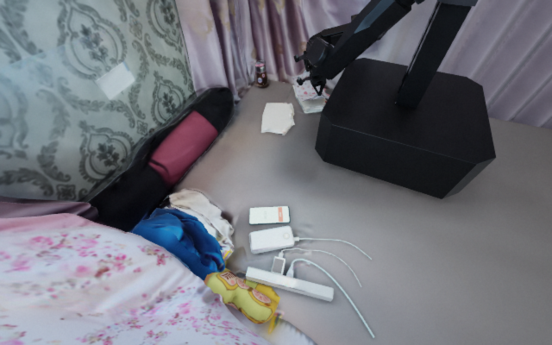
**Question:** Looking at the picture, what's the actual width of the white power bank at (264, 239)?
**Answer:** 74mm.

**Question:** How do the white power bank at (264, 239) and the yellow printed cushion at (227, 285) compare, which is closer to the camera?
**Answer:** The yellow printed cushion.

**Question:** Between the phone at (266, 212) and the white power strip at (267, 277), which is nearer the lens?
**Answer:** The white power strip.

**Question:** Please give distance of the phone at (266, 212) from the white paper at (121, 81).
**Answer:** 711mm.

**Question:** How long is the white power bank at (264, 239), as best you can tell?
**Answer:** 151mm.

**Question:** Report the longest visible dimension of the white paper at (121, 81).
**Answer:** 124mm.

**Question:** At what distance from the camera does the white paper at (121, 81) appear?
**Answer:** 841mm.

